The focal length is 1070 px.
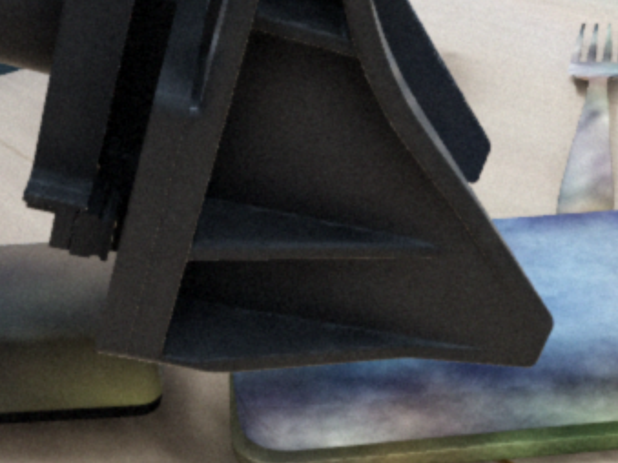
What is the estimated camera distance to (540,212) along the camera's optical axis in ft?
1.063

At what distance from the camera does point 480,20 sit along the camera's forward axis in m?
0.503

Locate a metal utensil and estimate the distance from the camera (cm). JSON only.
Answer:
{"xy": [586, 174], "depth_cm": 33.0}

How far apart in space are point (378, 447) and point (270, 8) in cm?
10.4

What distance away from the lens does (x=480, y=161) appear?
0.276m

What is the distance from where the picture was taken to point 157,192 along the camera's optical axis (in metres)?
0.165

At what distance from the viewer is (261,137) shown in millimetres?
180

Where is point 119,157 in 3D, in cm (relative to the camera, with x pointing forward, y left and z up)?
(19.8, 3.3, 1.3)

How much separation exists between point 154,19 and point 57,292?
0.091 metres

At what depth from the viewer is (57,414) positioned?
253mm

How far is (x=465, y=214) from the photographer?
188mm

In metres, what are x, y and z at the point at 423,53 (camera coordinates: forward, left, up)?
(0.260, -0.028, 0.044)

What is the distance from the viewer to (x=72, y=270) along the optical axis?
268mm
